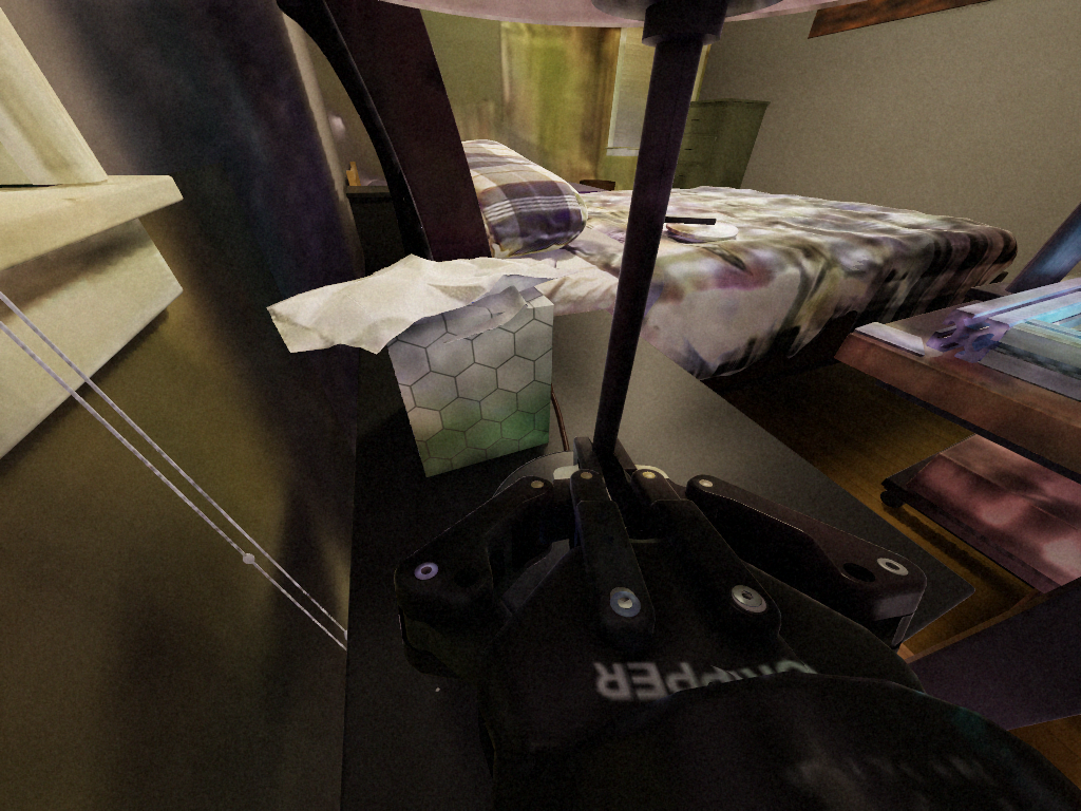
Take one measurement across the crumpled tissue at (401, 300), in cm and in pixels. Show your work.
Actual size ≈ 18.0 cm
Endpoints: (285, 342), (519, 258)
Size in pixels = sqrt((519 - 285)^2 + (342 - 258)^2) = 249 px
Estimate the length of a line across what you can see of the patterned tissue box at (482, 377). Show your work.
Actual size ≈ 10.8 cm
Endpoints: (403, 402), (551, 357)
Size in pixels = sqrt((551 - 403)^2 + (402 - 357)^2) = 155 px
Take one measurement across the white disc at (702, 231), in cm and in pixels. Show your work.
Actual size ≈ 19.9 cm
Endpoints: (669, 231), (737, 231)
Size in pixels = 737 - 669 = 68 px
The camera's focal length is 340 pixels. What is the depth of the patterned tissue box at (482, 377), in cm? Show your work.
Distance from the camera = focal length * actual size / size in pixels = 340 * 10.8 / 155 = 23.7 cm
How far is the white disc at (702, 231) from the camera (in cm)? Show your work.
Distance from the camera = focal length * actual size / size in pixels = 340 * 19.9 / 68 = 99.5 cm
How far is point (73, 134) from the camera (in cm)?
19.9
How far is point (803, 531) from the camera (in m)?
0.095
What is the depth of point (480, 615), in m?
0.077
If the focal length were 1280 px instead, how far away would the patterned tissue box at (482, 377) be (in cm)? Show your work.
Distance from the camera = focal length * actual size / size in pixels = 1280 * 10.8 / 155 = 89.2 cm
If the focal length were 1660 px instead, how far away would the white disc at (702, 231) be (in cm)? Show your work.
Distance from the camera = focal length * actual size / size in pixels = 1660 * 19.9 / 68 = 485.8 cm
